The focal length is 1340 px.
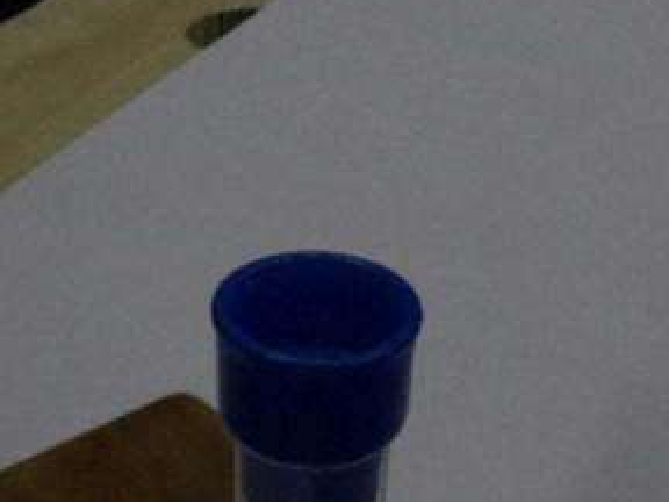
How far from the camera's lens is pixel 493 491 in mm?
281

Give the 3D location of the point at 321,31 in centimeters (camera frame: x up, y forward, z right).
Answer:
(7.8, 48.5, -0.4)

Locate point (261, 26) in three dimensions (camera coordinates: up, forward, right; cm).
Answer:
(8.0, 48.6, -2.6)

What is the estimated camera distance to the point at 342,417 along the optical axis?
10.0 cm

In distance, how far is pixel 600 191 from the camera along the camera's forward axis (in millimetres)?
396

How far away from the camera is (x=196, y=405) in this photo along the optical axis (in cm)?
16.4

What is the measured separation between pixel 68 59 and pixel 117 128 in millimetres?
99

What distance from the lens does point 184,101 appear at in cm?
43.1

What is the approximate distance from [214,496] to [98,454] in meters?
0.015

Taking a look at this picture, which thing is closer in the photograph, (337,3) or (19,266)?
(19,266)

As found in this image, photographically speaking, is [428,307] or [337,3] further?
[337,3]

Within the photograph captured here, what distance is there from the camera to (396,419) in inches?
4.11

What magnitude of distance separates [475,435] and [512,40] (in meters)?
0.227

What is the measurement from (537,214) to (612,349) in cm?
6.5

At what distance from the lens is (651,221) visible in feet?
1.255

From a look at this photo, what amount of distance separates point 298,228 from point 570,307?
0.078 meters

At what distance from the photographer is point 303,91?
1.451 feet

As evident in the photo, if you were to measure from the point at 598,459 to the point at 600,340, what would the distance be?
4.6 centimetres

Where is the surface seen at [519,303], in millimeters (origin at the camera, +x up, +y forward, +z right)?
(-13, 343, 47)

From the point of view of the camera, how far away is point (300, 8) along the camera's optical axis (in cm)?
50.3
